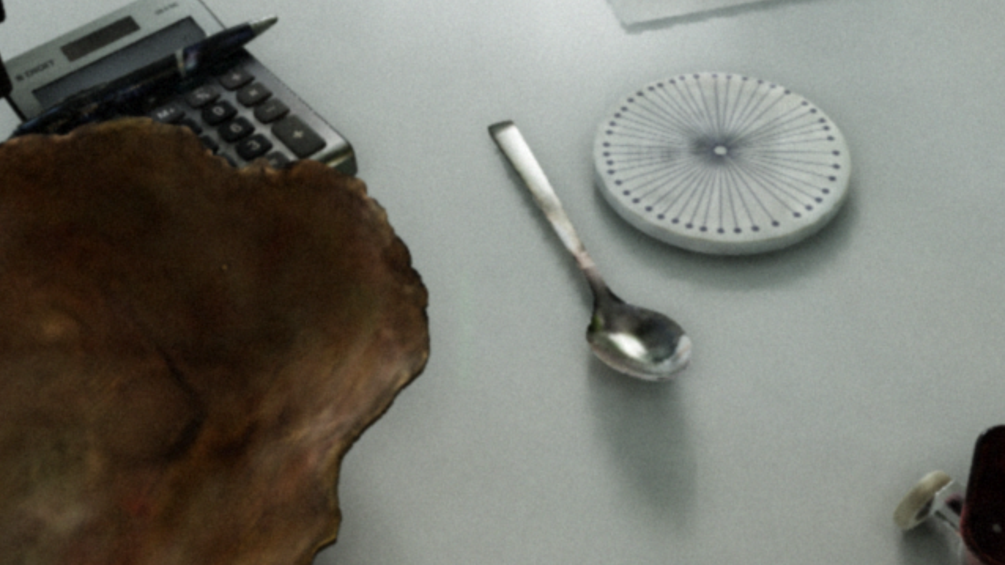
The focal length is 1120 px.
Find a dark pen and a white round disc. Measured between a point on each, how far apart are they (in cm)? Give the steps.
Dark pen: pixel (103, 103), depth ≈ 48.2 cm
White round disc: pixel (715, 140), depth ≈ 46.6 cm
Offset in the image plane ≈ 25.9 cm
Depth offset = 48.2 - 46.6 = 1.6 cm
Straight-line distance = √(offset in the image plane² + depth offset²) = √(25.9² + 1.6²) = 25.9 cm
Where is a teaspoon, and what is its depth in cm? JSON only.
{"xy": [663, 345], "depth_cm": 39.6}
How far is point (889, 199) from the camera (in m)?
0.448
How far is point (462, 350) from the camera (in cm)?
41.1
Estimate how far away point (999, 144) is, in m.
0.465
